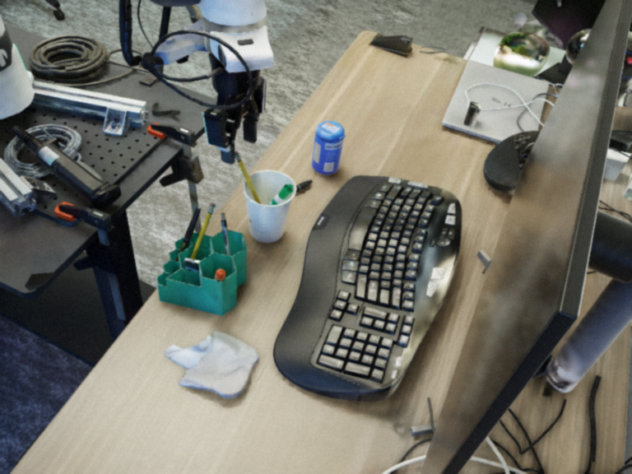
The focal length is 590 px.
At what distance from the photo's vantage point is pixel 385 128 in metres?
1.321

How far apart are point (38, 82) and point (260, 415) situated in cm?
83.0

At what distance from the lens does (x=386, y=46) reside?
1.547 meters

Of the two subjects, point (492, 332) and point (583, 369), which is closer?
point (492, 332)

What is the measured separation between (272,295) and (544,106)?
2.907ft

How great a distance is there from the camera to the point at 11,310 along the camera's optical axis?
1.718 metres

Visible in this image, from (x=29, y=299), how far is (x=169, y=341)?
105.1 centimetres

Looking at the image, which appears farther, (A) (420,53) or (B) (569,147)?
(A) (420,53)

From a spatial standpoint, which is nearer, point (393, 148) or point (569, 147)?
point (569, 147)

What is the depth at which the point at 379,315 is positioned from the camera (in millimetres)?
912

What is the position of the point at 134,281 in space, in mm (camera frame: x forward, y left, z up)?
(1433, 437, -108)

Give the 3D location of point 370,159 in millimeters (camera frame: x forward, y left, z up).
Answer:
(1243, -114, 163)

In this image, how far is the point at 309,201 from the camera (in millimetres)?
1139

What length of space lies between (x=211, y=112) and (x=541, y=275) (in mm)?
551

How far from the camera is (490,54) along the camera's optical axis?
2008 mm

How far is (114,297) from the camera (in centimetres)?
114.8

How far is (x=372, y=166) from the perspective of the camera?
122.8 centimetres
